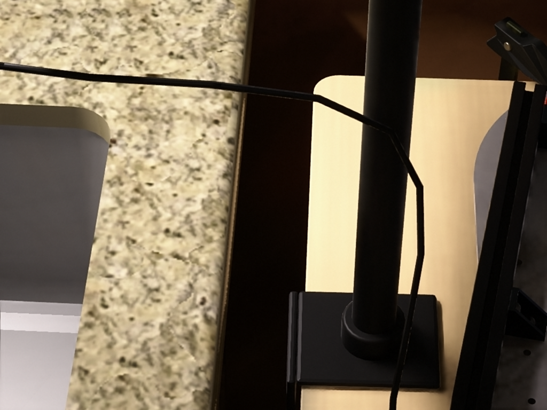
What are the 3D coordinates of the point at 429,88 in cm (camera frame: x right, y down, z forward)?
(12.0, -8.9, 133.7)

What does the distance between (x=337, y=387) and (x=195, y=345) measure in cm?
10.8

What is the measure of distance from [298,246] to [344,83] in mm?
360

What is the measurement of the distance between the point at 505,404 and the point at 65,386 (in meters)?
0.373

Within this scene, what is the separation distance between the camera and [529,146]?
49.10 inches

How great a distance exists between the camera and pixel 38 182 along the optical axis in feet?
4.238

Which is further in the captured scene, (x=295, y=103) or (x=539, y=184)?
(x=295, y=103)

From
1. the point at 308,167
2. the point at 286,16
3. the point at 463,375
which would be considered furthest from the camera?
the point at 308,167

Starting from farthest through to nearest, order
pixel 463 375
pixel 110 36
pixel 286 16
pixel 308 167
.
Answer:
1. pixel 308 167
2. pixel 286 16
3. pixel 110 36
4. pixel 463 375

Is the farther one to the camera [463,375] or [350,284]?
[350,284]

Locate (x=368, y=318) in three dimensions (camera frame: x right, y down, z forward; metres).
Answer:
(0.061, 0.073, 1.122)

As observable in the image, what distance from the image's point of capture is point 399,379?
1031 millimetres

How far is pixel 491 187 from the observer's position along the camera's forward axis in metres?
1.254

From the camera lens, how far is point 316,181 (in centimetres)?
126.6

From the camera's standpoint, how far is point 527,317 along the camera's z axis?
115.9cm

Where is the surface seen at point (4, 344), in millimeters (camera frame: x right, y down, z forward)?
(-209, 108, 1357)

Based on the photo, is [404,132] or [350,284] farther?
[350,284]

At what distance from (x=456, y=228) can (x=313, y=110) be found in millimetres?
158

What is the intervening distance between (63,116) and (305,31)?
31.0cm

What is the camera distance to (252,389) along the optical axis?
6.038ft

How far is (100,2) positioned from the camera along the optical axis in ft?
4.294

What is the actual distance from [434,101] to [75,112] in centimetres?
27.8

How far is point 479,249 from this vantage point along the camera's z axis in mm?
1211
